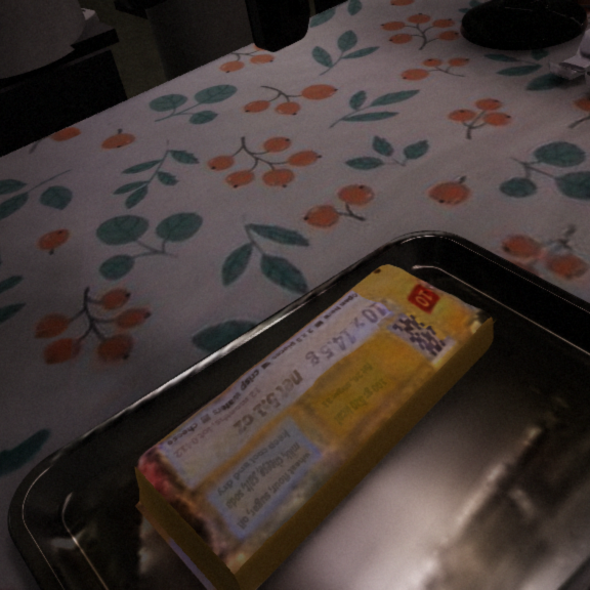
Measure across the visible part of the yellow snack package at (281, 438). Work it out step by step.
Actual size ≈ 16.8 cm
Endpoints: (172, 548), (434, 286)
Apparent size = sqrt((434 - 172)^2 + (548 - 286)^2) = 371 px
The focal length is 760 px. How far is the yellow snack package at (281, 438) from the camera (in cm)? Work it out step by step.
Depth = focal length * actual size / apparent size = 760 * 16.8 / 371 = 34.4 cm
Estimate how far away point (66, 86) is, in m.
0.73
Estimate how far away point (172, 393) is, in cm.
35.7
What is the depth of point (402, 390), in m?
0.32
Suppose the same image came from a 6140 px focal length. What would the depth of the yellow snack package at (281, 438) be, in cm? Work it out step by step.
Depth = focal length * actual size / apparent size = 6140 * 16.8 / 371 = 278.0 cm
